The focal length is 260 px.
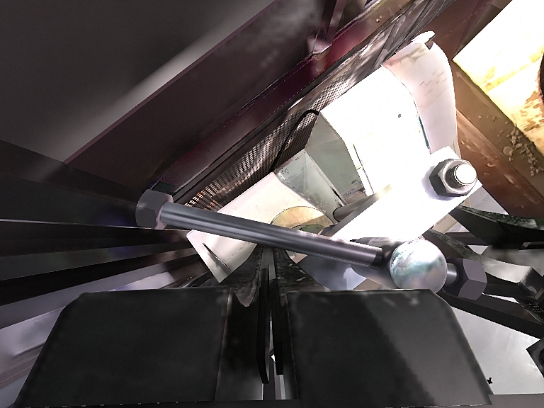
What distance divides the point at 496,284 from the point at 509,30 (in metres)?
0.485

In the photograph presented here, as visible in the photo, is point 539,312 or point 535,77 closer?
point 539,312

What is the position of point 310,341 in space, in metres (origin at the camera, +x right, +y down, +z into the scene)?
(0.004, 0.015, 0.029)

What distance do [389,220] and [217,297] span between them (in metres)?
0.187

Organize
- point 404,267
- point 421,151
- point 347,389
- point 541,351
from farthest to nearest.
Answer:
point 541,351, point 421,151, point 404,267, point 347,389

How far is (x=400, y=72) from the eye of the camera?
35.5cm

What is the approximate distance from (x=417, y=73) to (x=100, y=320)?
43.6 cm

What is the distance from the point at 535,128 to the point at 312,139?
48.7 cm

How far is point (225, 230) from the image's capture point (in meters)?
0.114

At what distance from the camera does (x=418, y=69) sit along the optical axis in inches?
13.98

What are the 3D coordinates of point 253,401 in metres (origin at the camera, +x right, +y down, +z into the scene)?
(-0.002, 0.019, 0.025)

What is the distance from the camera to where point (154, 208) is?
0.110 meters

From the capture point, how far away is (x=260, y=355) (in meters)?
0.075

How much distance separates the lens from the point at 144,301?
32 mm

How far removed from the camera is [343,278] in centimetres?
18.7

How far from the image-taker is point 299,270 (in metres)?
0.091

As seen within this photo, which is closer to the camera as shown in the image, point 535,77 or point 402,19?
point 402,19
